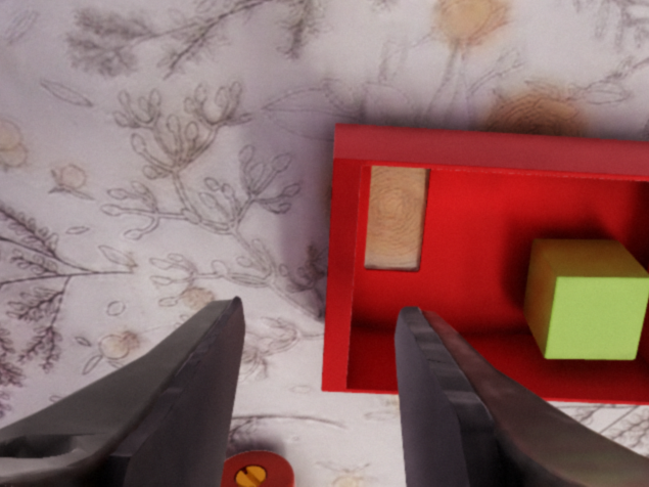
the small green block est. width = 3.5 cm
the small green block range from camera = 17.6 cm
